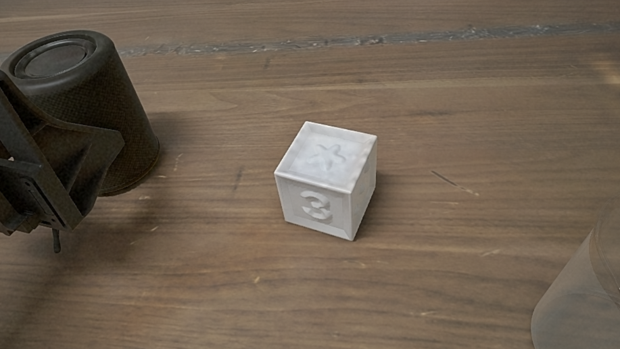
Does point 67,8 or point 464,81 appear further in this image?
point 67,8

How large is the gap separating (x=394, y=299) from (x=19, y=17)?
2.067 feet

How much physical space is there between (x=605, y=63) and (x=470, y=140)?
0.162 meters

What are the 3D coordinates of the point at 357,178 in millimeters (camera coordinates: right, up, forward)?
(29, -3, 255)

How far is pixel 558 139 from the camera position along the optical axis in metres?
0.332

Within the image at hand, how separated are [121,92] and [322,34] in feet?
0.806

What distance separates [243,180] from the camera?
1.098ft

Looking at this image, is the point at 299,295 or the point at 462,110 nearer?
the point at 299,295

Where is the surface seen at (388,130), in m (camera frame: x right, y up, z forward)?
(0.066, 0.036, 0.357)

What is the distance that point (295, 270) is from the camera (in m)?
0.276

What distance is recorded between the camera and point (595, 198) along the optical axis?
293 mm

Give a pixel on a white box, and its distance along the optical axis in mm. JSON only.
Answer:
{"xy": [314, 199], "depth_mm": 273}

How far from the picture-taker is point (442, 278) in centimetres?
26.3

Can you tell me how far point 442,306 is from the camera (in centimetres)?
25.1

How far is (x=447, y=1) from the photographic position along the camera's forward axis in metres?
0.491

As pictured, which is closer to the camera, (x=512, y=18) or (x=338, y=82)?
(x=338, y=82)

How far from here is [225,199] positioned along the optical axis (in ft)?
1.061

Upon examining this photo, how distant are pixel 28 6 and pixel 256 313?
0.603m
